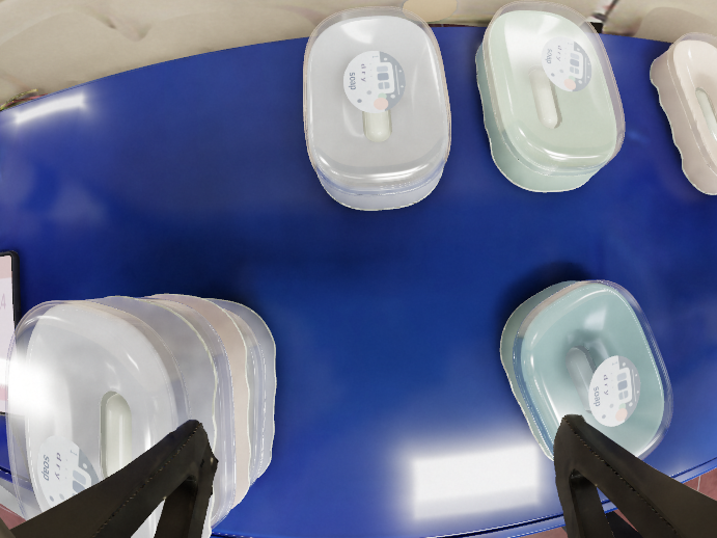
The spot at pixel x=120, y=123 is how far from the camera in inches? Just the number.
11.7
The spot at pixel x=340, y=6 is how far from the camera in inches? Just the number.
11.1
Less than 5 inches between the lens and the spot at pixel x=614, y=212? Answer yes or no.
No
